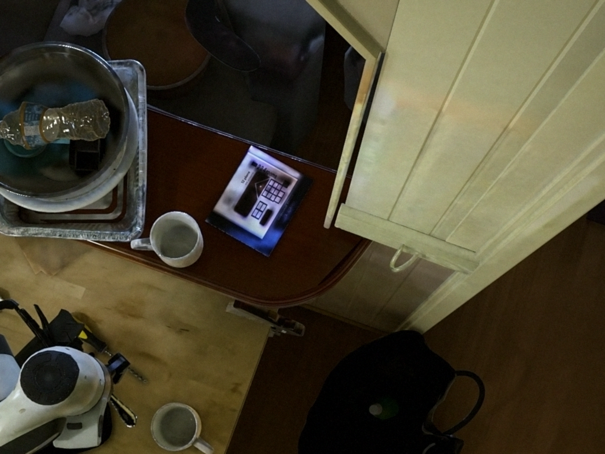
true width of the booklet = 0.13 m.
the white mug at 182,240 camera distance = 1.62 m.
the white mug at 182,240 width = 0.10 m.
